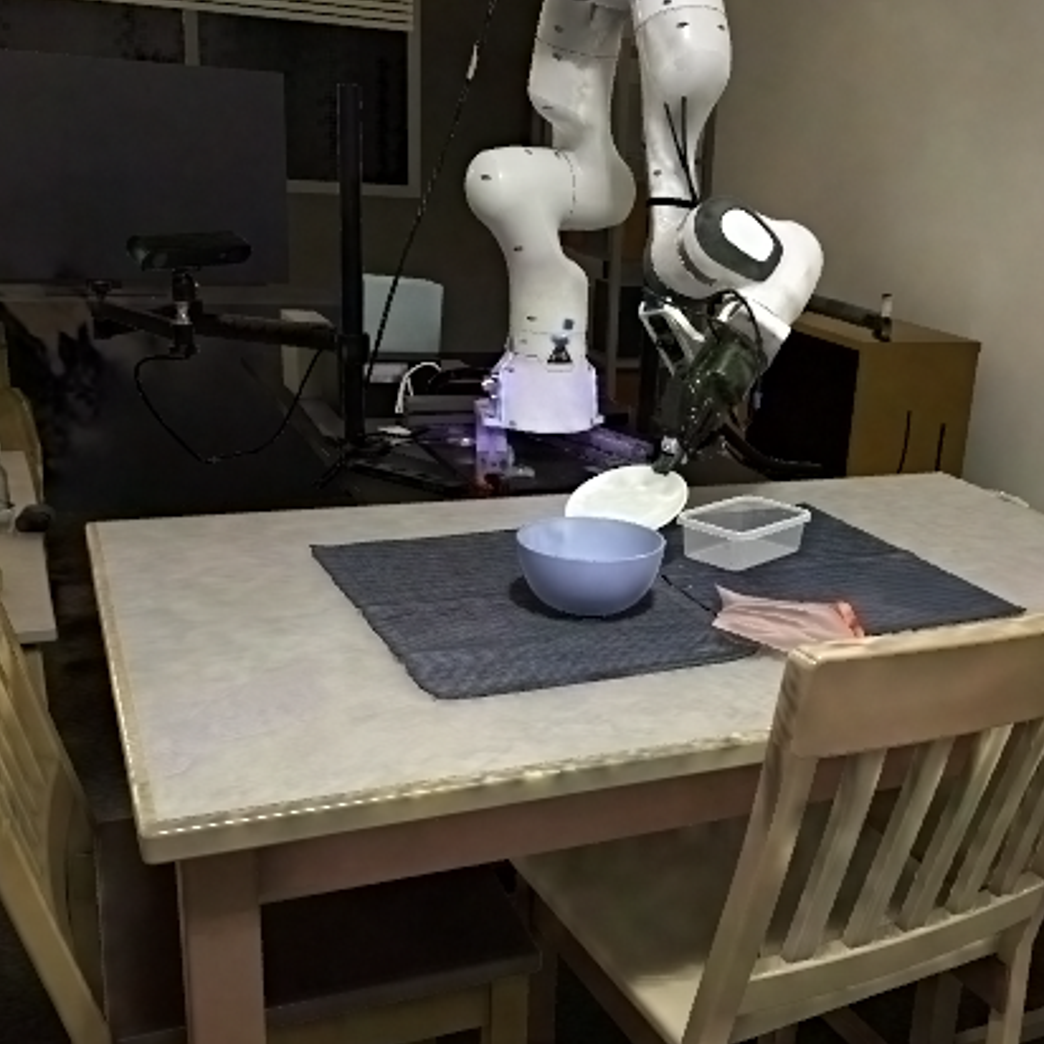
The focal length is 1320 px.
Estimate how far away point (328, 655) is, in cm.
119.3
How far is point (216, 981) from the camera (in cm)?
97.1
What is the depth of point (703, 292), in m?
1.604
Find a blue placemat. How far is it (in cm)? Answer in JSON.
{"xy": [454, 619], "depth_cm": 129.2}
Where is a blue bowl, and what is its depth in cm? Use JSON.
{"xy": [586, 553], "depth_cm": 140.1}
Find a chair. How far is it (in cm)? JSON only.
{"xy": [133, 903], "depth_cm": 132.6}
